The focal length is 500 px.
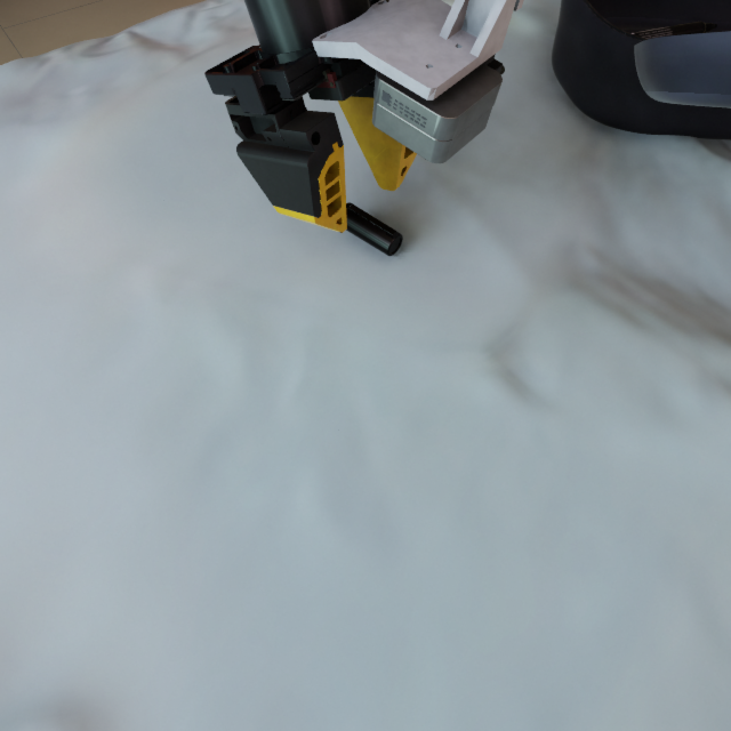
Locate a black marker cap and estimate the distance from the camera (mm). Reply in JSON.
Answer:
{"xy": [367, 225], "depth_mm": 327}

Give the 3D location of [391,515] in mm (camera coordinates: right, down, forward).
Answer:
(13, 74, 247)

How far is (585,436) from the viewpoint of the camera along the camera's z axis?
268 millimetres

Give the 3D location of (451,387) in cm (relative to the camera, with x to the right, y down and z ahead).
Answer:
(4.9, 1.3, 28.4)

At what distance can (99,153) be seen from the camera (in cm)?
38.5

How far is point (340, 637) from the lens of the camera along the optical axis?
220 millimetres

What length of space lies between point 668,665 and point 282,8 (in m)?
0.33

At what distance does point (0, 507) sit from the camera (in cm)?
24.9

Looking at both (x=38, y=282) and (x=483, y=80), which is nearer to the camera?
(x=483, y=80)

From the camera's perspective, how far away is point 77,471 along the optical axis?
0.848ft

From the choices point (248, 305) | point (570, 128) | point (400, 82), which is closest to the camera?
point (400, 82)

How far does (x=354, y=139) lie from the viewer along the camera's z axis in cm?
39.9

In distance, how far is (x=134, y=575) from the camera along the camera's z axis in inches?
9.29

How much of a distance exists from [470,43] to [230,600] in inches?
10.34

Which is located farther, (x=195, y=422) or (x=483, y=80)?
(x=195, y=422)

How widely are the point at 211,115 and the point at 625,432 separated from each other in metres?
0.38

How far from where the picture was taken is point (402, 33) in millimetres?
207

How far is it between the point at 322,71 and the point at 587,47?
257 mm
